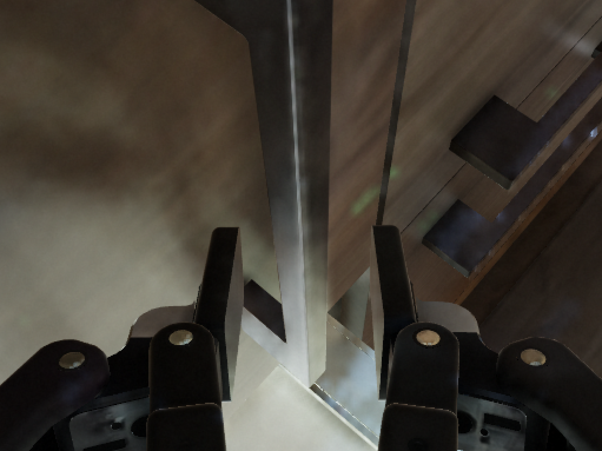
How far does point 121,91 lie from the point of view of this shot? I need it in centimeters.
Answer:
That's 14.4cm.
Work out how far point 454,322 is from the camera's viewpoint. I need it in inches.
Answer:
Its depth is about 6.0in.
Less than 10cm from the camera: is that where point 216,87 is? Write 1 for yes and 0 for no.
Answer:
0
